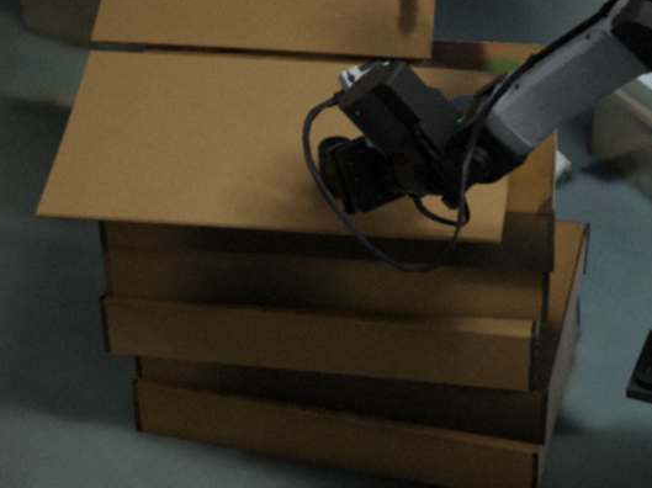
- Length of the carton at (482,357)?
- ~1.5 feet
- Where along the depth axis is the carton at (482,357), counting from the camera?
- ~6.8 feet
